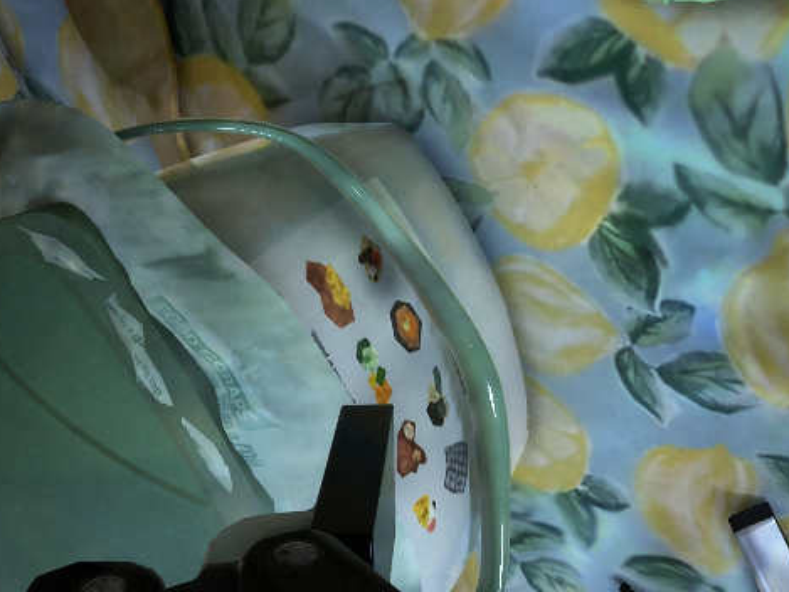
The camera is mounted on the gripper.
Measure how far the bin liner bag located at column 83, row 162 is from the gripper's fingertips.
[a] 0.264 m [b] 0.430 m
a
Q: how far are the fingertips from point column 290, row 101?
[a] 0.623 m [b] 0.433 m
b
